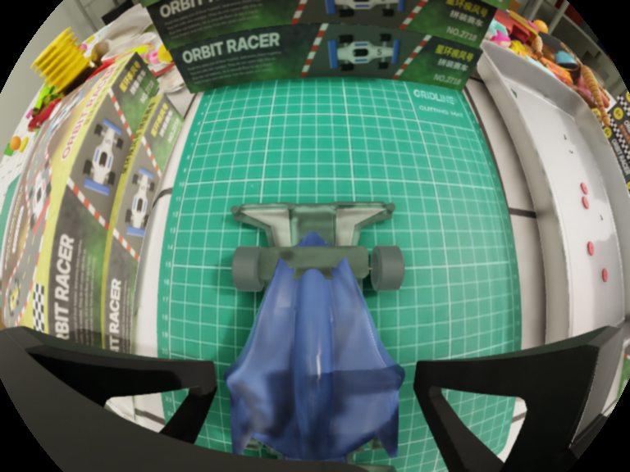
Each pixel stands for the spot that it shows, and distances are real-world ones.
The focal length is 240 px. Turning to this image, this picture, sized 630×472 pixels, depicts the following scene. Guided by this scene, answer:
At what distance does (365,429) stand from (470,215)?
12.8 centimetres

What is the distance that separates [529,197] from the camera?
12.9 centimetres

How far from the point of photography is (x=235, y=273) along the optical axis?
0.096 m

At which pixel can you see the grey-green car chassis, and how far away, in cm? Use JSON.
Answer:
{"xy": [282, 238], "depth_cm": 11.5}

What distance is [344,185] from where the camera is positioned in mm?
129

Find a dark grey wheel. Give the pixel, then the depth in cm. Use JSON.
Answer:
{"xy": [384, 264], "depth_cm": 9.5}

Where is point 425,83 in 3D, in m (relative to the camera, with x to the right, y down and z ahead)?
(0.091, -0.126, 0.154)

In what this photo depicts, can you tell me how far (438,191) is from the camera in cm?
12.8

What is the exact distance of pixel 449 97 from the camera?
15.1 centimetres

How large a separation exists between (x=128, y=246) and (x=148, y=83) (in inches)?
5.34

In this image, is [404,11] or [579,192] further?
[579,192]

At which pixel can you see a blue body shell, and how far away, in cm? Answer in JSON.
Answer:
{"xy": [311, 365], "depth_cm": 7.6}

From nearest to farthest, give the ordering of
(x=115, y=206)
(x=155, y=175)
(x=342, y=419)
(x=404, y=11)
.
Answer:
(x=342, y=419) → (x=404, y=11) → (x=115, y=206) → (x=155, y=175)

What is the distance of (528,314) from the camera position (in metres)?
0.107

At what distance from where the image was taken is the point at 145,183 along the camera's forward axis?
14.4 centimetres

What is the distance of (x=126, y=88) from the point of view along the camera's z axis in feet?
0.371

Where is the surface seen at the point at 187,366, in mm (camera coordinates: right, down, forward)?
(-43, 44, 63)

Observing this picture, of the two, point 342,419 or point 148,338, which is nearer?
point 342,419

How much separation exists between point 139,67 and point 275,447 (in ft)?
0.849

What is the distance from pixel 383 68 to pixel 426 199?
0.109m
